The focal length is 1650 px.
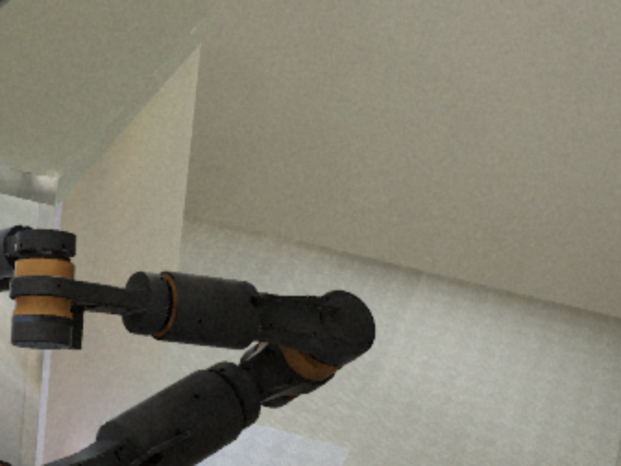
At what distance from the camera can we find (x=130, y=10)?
2800 mm

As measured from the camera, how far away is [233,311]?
56.65 inches

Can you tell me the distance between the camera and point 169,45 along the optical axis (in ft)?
8.82

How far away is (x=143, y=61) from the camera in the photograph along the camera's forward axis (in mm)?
2617

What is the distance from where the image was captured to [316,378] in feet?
5.11

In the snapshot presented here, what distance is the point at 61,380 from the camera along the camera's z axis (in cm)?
255.8

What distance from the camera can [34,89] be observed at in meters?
2.48

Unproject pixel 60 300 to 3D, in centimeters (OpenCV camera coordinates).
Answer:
(-20.7, 5.6, 135.1)

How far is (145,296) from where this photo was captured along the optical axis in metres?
1.40

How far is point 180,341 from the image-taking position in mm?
1431
